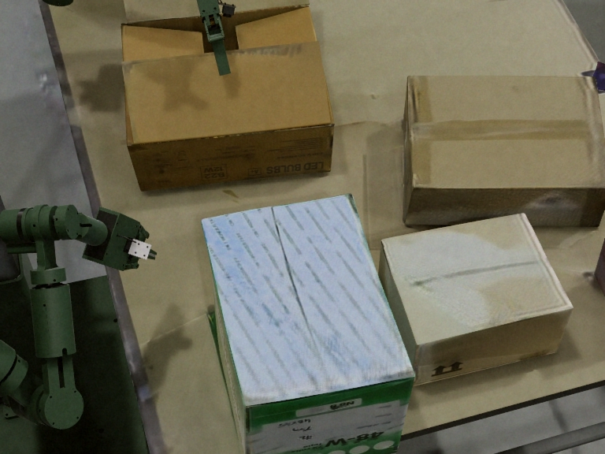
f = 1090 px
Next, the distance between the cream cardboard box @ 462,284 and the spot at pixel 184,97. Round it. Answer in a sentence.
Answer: It's about 0.7 meters.
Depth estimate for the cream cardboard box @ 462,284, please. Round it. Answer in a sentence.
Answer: It's roughly 2.0 meters from the lens.
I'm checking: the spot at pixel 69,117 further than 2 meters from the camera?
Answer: yes
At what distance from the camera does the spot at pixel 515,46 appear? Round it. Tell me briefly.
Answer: Estimated at 2.6 meters.
